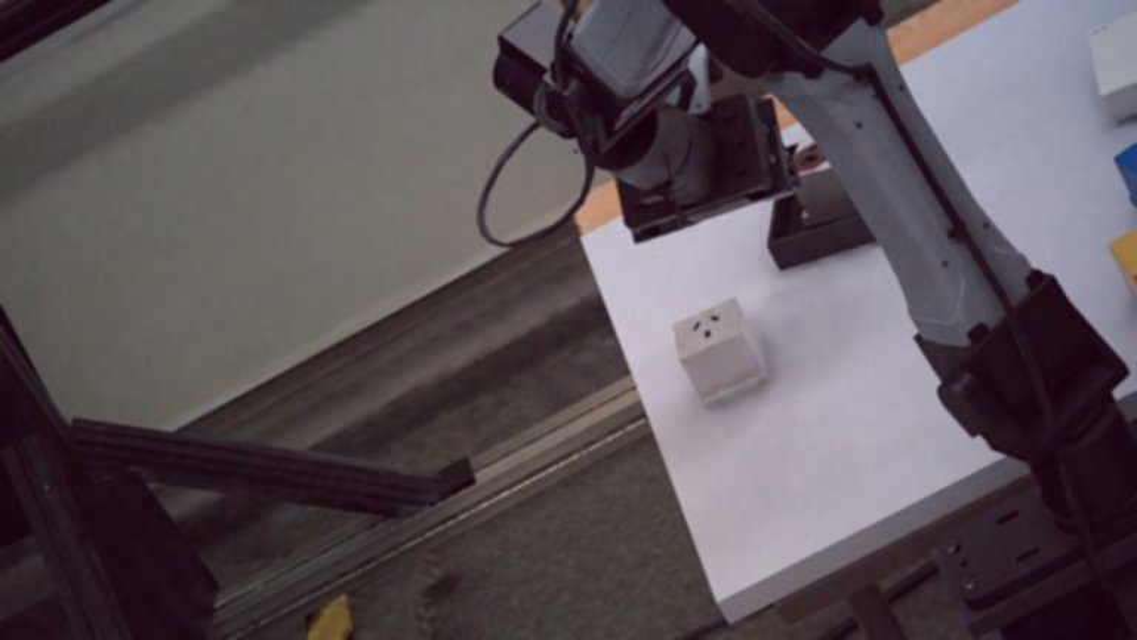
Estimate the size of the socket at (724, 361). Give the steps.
Real size ≈ 6.4 cm
Edge pixels: (702, 311), (740, 395)
Size in the image = sqrt((740 - 702)^2 + (395 - 311)^2) = 92 px
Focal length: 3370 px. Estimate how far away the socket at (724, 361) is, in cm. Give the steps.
Distance from the camera = focal length * real size / size in the image = 3370 * 6.4 / 92 = 234.4 cm
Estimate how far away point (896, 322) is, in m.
2.231
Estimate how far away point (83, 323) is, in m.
3.622
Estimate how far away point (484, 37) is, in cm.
354.1
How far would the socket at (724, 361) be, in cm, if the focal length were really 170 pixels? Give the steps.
Distance from the camera = focal length * real size / size in the image = 170 * 6.4 / 92 = 11.8 cm
